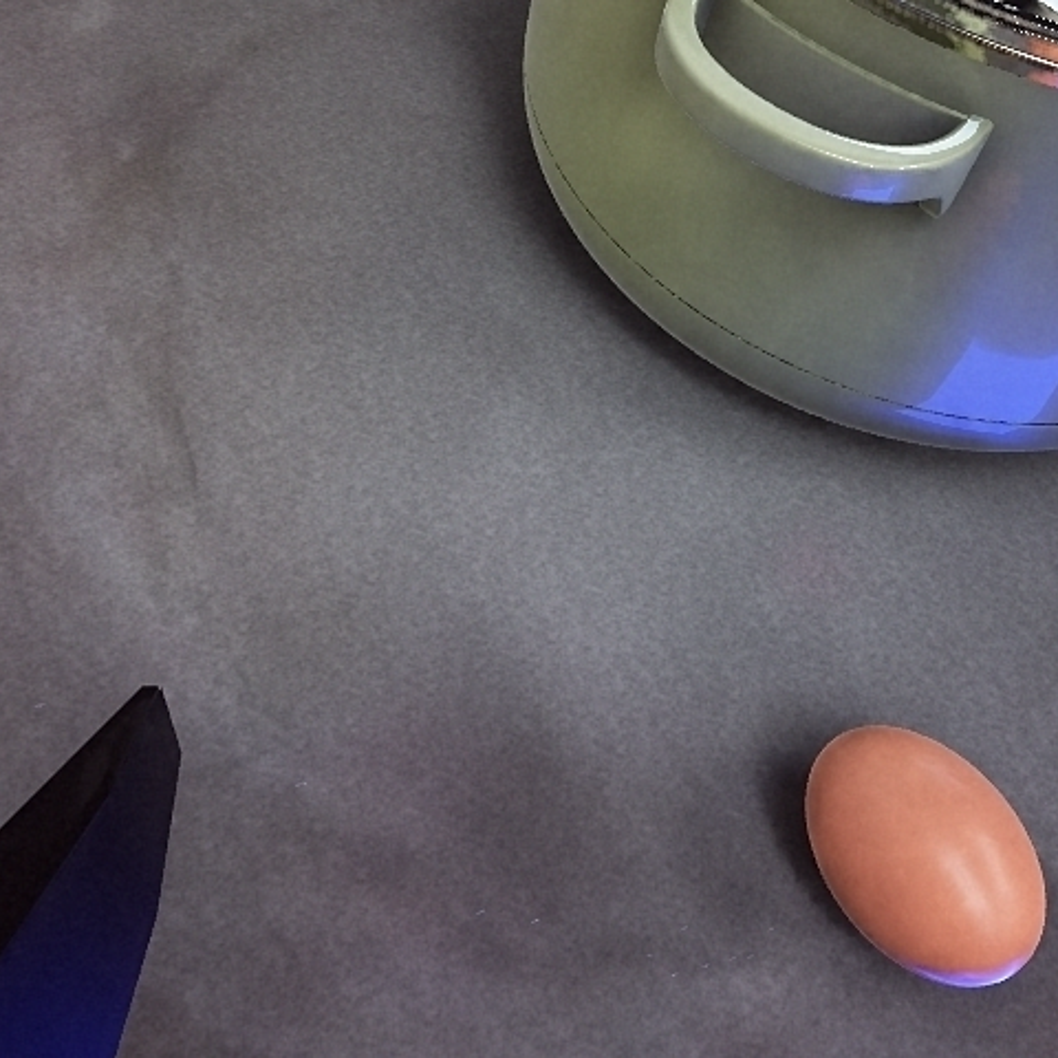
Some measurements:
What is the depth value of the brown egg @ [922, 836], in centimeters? 26.6 centimeters.
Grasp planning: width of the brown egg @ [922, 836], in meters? 0.042 meters.
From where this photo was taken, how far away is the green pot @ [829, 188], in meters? 0.258 meters.
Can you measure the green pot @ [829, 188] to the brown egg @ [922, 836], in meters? 0.133 meters.
